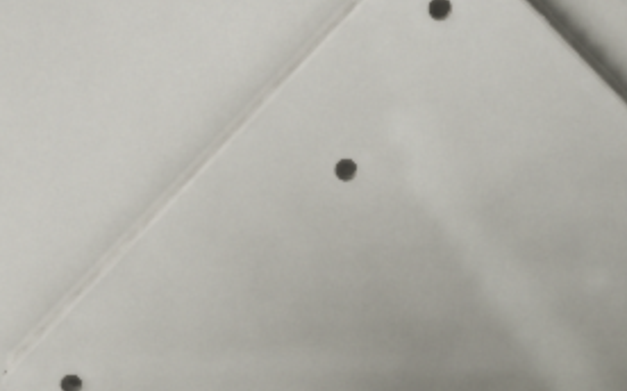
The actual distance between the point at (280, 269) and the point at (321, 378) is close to 2.1 cm.
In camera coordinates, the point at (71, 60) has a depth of 21.9 cm.
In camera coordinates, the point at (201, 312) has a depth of 22.0 cm.
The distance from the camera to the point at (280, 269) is 21.8 cm.
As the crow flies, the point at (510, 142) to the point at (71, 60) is 7.5 cm.
